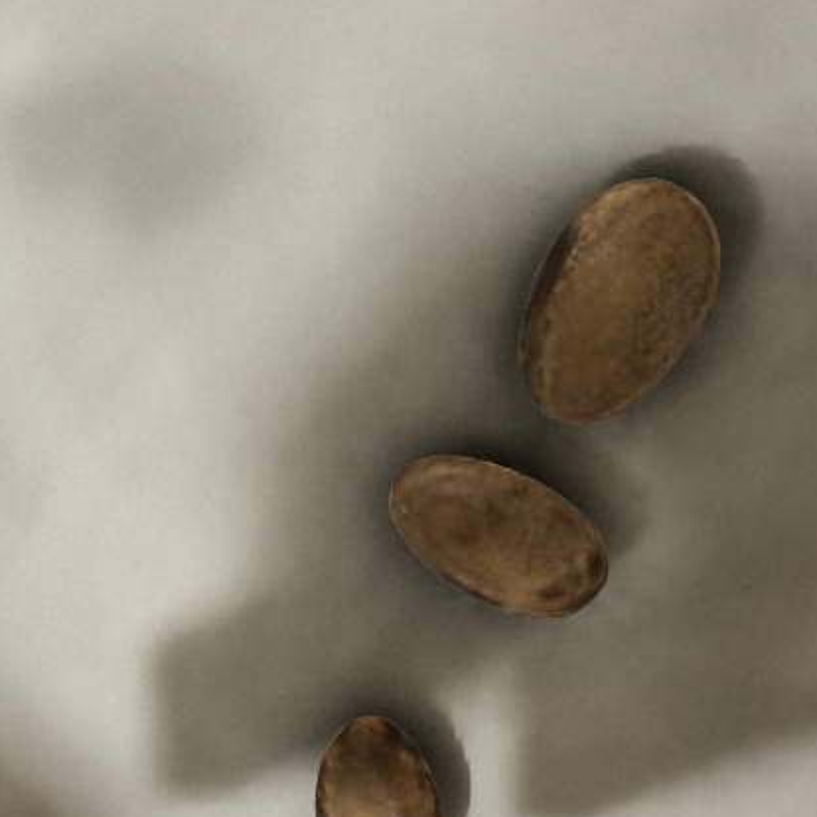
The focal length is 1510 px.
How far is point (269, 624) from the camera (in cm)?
14.9
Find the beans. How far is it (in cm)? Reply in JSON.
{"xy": [626, 318], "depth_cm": 11.9}
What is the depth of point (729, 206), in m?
0.12
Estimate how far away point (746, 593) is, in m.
0.14
